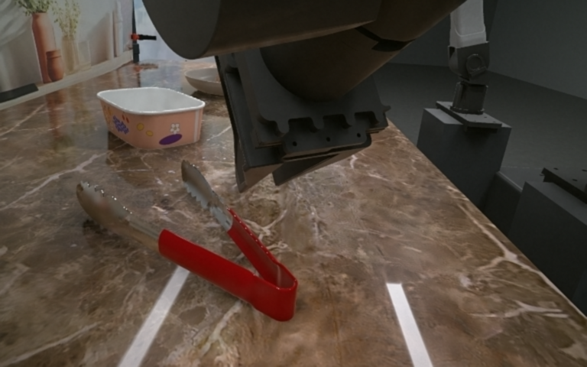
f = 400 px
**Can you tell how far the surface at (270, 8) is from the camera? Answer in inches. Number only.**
3.4

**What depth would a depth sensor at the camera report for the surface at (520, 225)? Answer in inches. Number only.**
21.2

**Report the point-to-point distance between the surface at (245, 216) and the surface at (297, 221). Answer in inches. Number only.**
2.0

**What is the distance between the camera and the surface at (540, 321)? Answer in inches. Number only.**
10.9

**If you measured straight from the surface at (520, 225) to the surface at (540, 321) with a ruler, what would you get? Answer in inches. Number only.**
11.8

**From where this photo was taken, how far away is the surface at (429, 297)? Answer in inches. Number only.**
11.5

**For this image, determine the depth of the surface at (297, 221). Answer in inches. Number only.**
15.3

